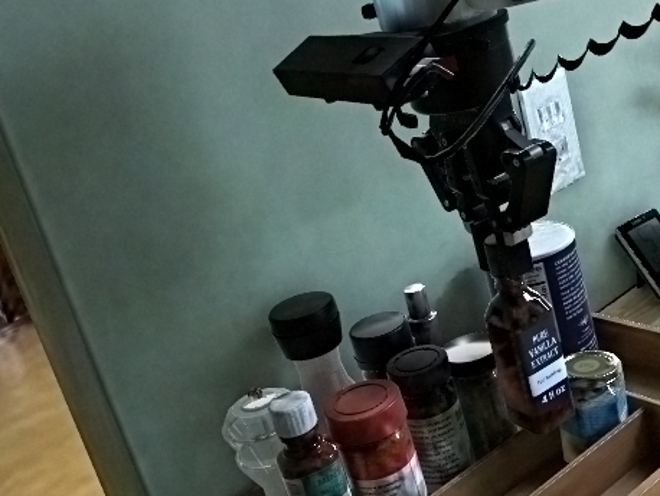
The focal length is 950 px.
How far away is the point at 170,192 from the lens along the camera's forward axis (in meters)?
0.688

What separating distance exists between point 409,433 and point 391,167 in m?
0.231

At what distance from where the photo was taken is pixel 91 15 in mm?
642

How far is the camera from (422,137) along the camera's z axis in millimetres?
663

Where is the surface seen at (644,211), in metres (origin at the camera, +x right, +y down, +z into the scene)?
(0.342, -0.040, 0.997)

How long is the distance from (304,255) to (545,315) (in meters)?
0.202

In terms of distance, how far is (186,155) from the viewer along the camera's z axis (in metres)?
0.691

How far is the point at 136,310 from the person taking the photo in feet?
2.246

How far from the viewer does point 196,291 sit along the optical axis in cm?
70.9

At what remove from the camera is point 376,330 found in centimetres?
72.8

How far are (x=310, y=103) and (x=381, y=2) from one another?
0.176m

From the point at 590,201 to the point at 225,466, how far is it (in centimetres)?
45.2

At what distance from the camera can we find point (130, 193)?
67.2 cm

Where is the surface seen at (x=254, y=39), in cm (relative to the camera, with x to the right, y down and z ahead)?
(-5.4, -15.3, 71.0)

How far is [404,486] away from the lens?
66.8 centimetres

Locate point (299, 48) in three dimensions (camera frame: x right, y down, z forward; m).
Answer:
(-0.019, -0.128, 0.614)
